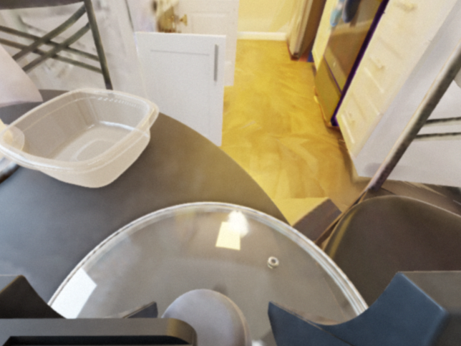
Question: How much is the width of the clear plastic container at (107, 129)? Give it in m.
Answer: 0.161 metres.

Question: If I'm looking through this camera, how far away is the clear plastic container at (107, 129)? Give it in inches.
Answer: 14.6 inches.

